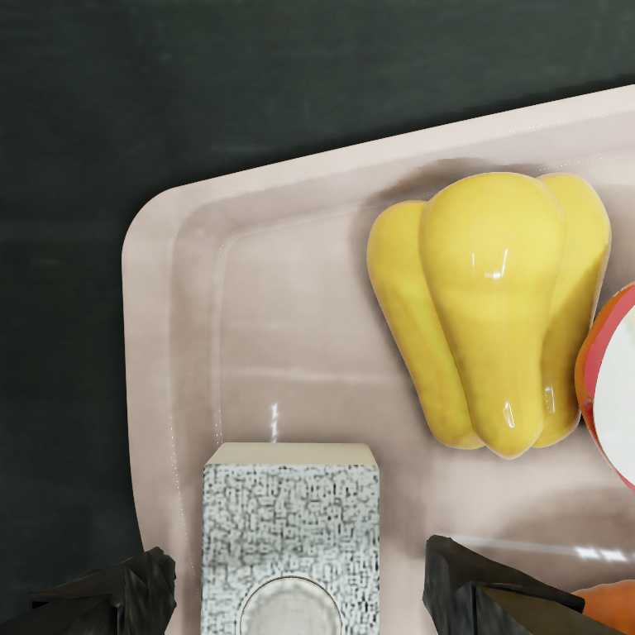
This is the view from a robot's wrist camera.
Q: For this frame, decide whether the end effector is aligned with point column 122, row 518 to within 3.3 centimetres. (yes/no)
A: no
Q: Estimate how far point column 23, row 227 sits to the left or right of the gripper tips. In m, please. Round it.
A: left: 0.08
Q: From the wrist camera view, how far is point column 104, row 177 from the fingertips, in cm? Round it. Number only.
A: 11
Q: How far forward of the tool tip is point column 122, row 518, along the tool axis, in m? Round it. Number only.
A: 0.02
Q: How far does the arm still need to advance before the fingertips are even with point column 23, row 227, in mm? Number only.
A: 26
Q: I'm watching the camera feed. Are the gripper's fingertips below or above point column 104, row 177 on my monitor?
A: below
